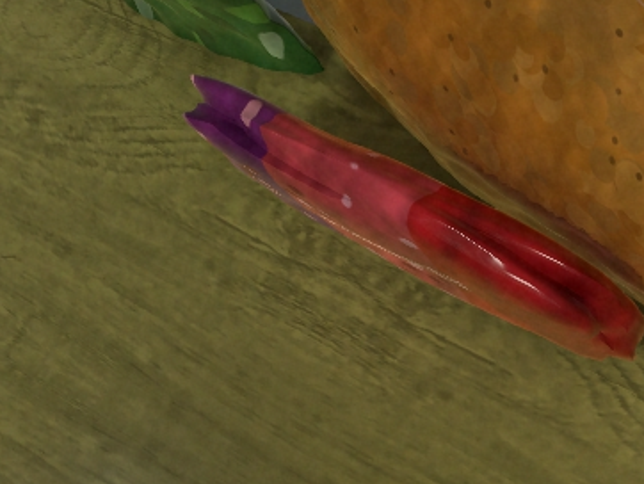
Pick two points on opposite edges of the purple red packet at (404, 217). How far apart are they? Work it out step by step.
Physical size ≈ 15.2 cm
Edge pixels: (190, 110), (642, 336)
Size in the image = sqrt((642 - 190)^2 + (336 - 110)^2) = 505 px
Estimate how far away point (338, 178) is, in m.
0.326
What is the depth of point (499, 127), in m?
0.319
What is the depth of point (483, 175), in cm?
35.2
